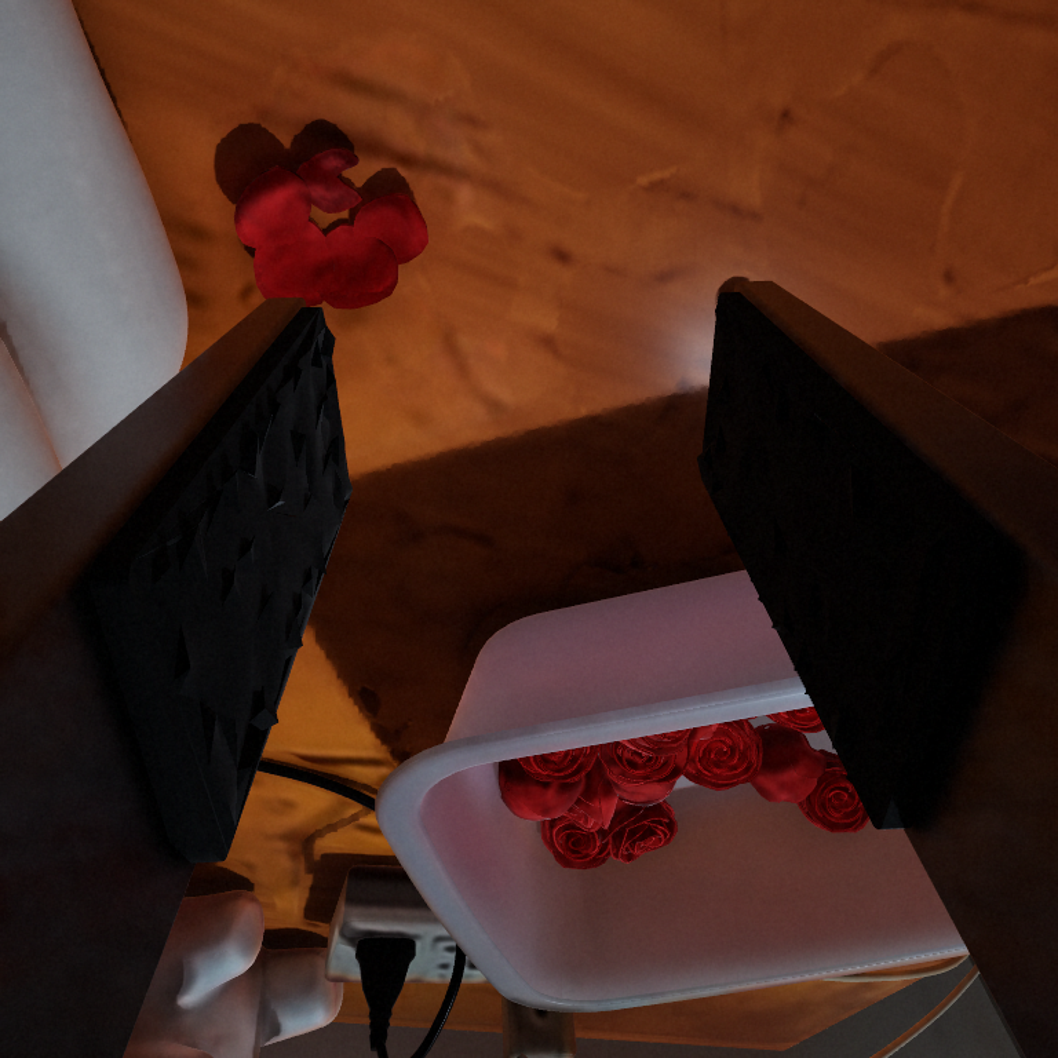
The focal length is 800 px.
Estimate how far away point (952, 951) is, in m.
0.33
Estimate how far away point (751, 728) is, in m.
0.32
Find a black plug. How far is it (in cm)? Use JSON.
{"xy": [378, 973], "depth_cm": 37.8}
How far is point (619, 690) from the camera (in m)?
0.23
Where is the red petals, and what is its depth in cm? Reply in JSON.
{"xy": [347, 277], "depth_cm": 18.9}
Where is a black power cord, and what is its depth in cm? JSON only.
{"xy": [280, 768], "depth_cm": 33.0}
